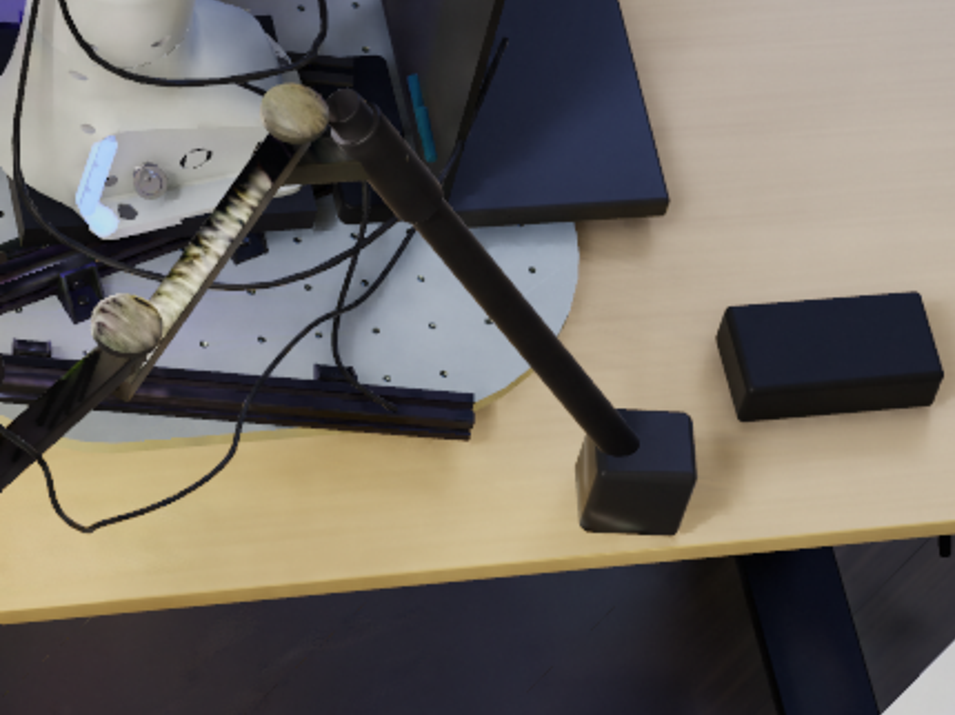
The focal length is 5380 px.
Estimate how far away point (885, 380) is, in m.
3.74
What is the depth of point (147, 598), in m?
3.56
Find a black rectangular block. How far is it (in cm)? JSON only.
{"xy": [800, 363], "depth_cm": 372.9}
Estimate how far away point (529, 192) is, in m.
3.77
